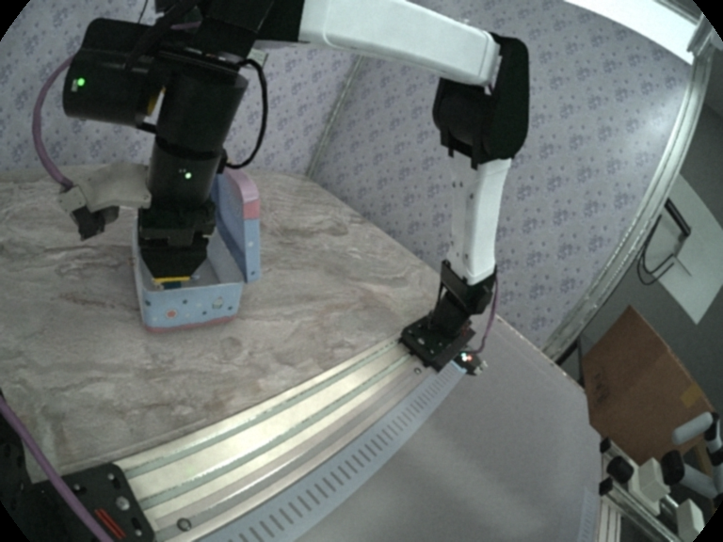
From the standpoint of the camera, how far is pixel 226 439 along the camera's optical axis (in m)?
0.227

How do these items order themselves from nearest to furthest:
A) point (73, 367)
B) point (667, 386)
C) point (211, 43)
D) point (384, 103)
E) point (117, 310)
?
point (211, 43), point (73, 367), point (117, 310), point (667, 386), point (384, 103)

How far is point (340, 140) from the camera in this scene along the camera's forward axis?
100.3cm

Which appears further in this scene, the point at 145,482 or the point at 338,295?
the point at 338,295

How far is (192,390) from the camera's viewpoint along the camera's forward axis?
0.250 metres

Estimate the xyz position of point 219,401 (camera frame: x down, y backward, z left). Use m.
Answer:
(0.133, -0.256, 0.144)

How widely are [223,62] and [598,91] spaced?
0.826 m

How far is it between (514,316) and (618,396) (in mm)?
357

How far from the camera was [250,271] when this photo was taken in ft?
1.056

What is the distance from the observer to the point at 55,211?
317mm

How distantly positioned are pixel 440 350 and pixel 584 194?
53.5 cm

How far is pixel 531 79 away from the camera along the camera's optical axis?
22.80 inches

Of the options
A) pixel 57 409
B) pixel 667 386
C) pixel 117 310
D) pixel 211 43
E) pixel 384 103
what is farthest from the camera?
pixel 384 103

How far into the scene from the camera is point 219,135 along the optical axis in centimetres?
17.2

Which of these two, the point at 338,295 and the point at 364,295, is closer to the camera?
the point at 338,295

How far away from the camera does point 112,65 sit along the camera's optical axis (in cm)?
10.0

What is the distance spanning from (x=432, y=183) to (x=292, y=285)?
54.4 cm

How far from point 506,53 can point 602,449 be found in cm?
70.1

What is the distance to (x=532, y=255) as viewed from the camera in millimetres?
670

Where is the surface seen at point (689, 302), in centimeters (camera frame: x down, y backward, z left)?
(10.7, -54.8, -111.6)

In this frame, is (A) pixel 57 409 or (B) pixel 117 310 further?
(B) pixel 117 310

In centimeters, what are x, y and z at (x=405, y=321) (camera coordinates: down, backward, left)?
(9.2, -52.9, -8.0)

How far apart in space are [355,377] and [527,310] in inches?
21.78
